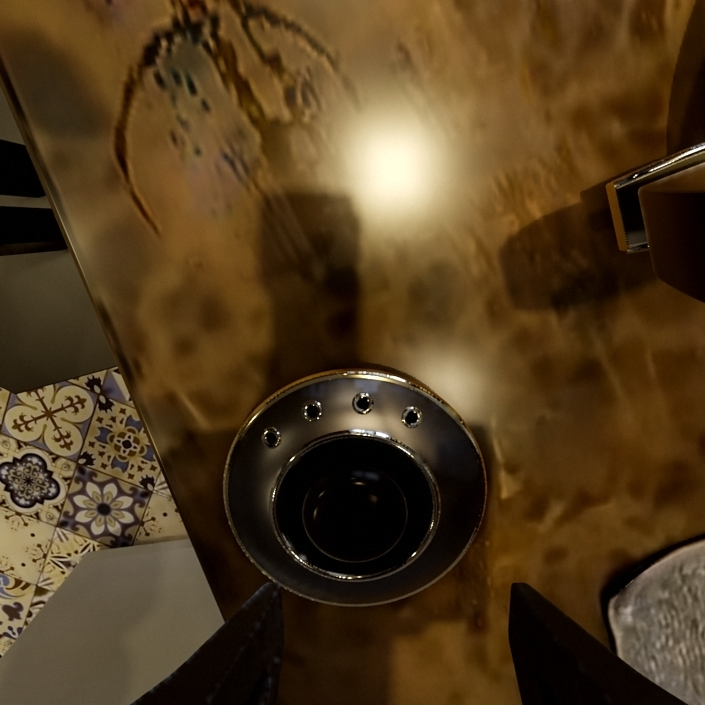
Tell me which is closer to the gripper: the point at [163, 185] or the point at [362, 427].
1. the point at [163, 185]
2. the point at [362, 427]
2.
Give the fingertip-relative position of the point at [254, 101], gripper frame.
1. 38 mm right, 107 mm up and 63 mm forward
2. 38 mm left, 107 mm down and 63 mm forward
3. 38 mm right, 107 mm down and 63 mm forward
4. 38 mm left, 107 mm up and 63 mm forward
4.
Vertically, in the gripper's view, how far is the silver kettle lid at pixel [392, 458] from the jaws' center line?
8 mm up
How far must I push the gripper forward so the fingertips line up with the silver kettle lid at pixel [392, 458]?
1. 25 mm
2. 94 mm
3. 49 mm
3.
